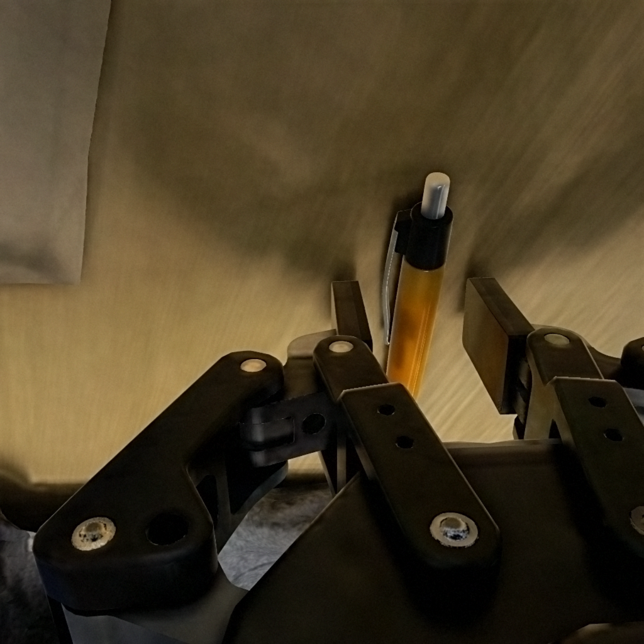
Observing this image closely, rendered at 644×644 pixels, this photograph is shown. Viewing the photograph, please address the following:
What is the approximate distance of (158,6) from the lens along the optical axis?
0.118 m

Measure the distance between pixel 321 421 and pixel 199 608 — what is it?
0.054 metres

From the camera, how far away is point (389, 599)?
7.4 centimetres

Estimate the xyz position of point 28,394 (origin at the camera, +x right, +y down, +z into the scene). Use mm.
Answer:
(-98, 24, 204)

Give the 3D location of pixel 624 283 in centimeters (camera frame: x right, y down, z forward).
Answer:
(8.9, -1.1, 17.9)

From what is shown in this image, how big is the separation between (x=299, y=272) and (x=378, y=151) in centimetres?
4.2

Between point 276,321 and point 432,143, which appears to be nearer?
point 432,143

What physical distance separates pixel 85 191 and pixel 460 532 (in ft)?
0.381

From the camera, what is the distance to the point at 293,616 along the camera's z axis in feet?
0.238

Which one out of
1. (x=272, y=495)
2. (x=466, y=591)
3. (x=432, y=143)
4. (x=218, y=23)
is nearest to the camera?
(x=466, y=591)

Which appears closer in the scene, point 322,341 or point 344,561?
point 344,561

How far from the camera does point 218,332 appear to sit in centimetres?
18.6

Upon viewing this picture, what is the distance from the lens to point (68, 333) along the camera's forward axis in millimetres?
183

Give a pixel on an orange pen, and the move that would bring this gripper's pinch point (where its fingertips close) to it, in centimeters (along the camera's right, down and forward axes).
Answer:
[429, 235], offset (0.1, -1.8, -2.7)

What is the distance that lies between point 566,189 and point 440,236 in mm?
36

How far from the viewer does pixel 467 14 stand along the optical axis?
0.122 metres

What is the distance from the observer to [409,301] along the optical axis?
164 mm

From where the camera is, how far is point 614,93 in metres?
0.136
